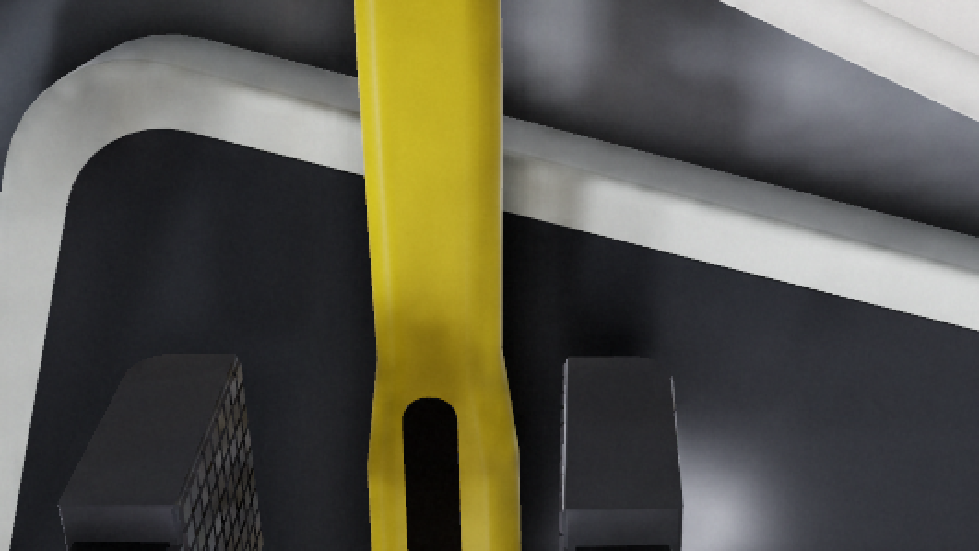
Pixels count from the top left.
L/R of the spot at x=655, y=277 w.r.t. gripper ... right
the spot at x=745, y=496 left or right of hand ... right
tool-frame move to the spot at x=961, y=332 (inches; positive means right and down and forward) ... +2, +0, +1
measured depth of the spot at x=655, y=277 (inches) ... 5
